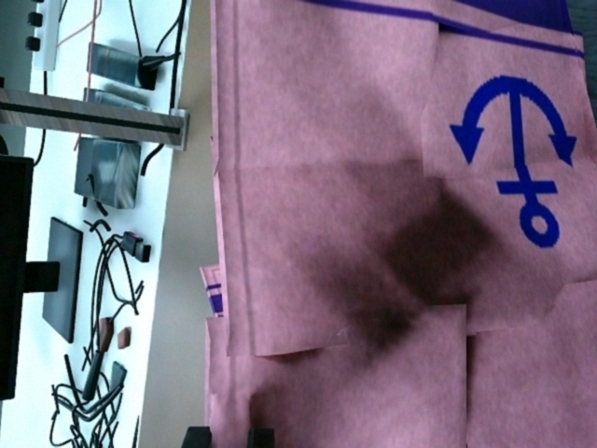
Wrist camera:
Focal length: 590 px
the surface at <235, 181> depth (from camera) ... 0.193 m.
the small black box at pixel <136, 241> camera range ... 0.901 m.
sensor-to-surface at <570, 403> distance ... 0.221 m.
the surface at <581, 39> or the surface at <377, 255> nearer camera ... The surface at <377, 255>.
camera-to-surface at <164, 256> distance ... 0.852 m.
